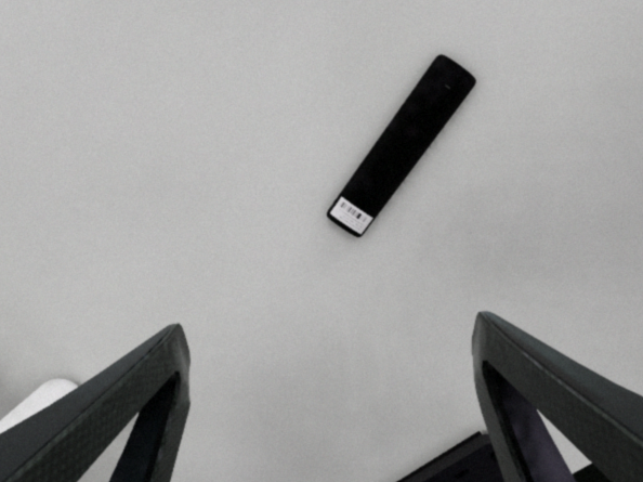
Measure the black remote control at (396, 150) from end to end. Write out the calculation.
Real size ≈ 14.7 cm
Edges: (340, 227), (459, 65)
Apparent size = sqrt((459 - 340)^2 + (227 - 65)^2) = 201 px
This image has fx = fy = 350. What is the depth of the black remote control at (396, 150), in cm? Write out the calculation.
Distance = focal length * real size / apparent size = 350 * 14.7 / 201 = 25.6 cm
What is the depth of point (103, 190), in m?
0.300
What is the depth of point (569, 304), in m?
0.298
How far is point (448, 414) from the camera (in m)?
0.331
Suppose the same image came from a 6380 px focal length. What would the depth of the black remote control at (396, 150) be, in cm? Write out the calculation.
Distance = focal length * real size / apparent size = 6380 * 14.7 / 201 = 466.6 cm
